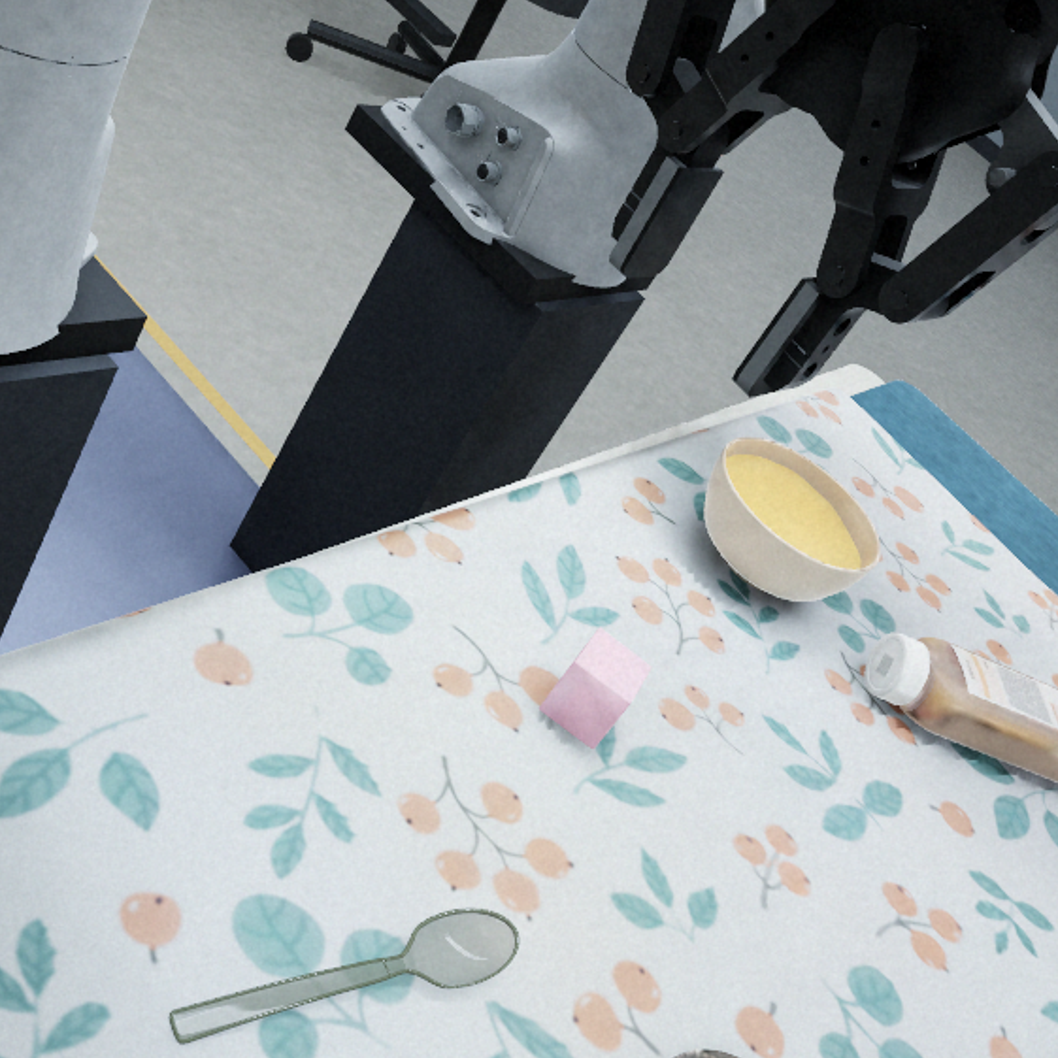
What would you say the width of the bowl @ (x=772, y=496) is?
4.3 inches
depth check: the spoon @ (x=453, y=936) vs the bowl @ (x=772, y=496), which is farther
the bowl
